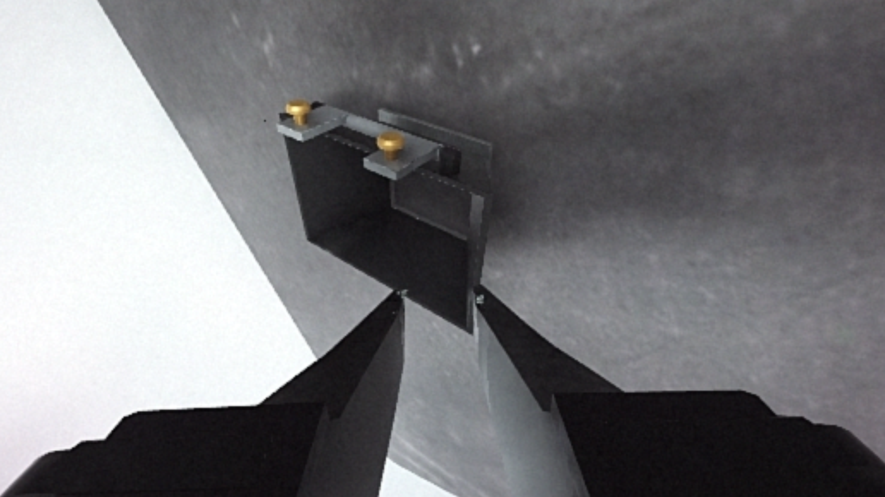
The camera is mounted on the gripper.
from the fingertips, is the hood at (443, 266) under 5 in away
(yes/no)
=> Yes.
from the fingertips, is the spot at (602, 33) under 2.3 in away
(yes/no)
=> No.
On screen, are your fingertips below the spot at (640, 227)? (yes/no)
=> Yes.
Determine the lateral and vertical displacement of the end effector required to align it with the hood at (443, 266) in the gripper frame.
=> Right 0.2 in and down 1.5 in.
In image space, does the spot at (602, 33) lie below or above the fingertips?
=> Above.
